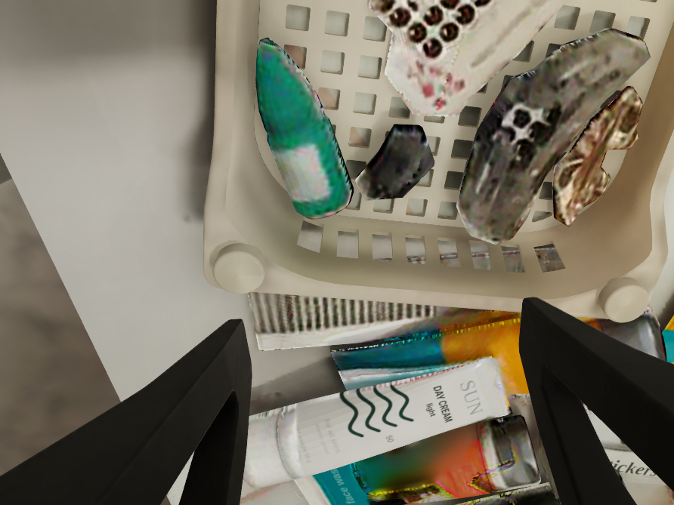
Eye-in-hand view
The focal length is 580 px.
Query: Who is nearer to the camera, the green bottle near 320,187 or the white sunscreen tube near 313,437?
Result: green bottle
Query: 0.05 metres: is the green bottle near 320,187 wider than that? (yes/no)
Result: no
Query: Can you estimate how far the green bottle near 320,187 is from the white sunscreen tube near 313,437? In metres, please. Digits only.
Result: 0.123
